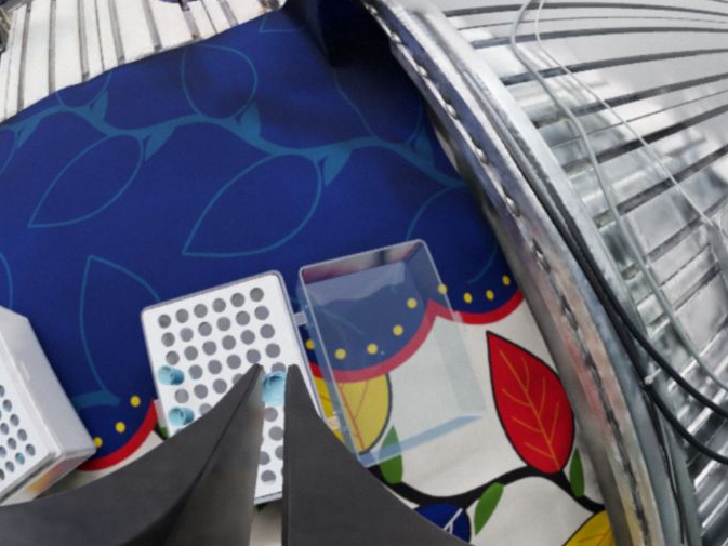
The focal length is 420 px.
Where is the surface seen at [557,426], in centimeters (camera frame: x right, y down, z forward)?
(14.6, 11.2, 27.6)

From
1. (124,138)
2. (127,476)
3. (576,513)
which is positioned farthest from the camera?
(124,138)

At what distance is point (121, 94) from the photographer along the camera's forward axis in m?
0.315

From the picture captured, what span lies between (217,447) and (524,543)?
0.287 meters

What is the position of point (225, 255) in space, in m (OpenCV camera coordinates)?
(-0.097, -0.012, 0.283)

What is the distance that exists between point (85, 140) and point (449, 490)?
40.2 centimetres

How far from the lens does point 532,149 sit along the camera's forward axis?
0.845ft

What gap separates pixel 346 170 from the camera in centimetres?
31.6

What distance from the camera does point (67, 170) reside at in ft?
0.936

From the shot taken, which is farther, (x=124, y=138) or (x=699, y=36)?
(x=699, y=36)

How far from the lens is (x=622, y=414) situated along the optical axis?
219 millimetres

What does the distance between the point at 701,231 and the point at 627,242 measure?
11.2 centimetres

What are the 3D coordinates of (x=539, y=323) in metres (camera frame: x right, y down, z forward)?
(0.135, 0.038, 0.303)

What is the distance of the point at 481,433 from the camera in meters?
0.269

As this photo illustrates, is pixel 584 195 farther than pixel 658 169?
No

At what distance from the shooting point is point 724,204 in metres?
0.300

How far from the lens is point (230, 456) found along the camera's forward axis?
0.070 meters

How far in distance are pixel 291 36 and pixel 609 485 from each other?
0.483 m

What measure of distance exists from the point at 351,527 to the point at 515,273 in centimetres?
29.6

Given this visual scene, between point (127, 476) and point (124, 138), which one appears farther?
point (124, 138)

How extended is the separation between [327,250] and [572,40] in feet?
0.968

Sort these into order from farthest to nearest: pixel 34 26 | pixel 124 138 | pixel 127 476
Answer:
pixel 34 26, pixel 124 138, pixel 127 476

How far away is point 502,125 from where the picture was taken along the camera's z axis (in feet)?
0.852
